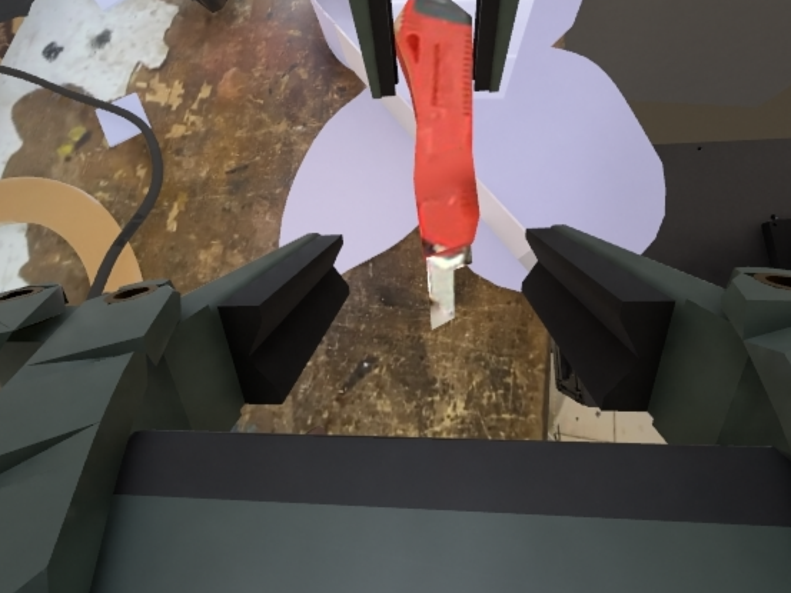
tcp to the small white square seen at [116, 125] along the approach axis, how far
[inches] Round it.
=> About 9 inches, forward only.
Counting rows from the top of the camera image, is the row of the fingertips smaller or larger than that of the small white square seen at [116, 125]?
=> The row number is larger for the fingertips.
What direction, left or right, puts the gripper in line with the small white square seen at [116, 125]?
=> Left, that's it.
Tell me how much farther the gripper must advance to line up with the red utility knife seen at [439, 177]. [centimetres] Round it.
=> I'd say 5 centimetres.
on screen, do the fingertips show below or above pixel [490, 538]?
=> In the camera image, the fingertips are above pixel [490, 538].
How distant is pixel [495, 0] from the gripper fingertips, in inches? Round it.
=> That's about 4 inches.
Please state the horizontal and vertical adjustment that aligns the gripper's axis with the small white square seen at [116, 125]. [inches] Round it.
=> Go 14 inches to the left and 3 inches up.
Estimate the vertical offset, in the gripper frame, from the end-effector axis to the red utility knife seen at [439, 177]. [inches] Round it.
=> You'd move 1 inch up.
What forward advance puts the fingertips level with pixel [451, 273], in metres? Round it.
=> Close to 0.04 metres.
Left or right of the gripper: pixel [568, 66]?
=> It's right for pixel [568, 66].
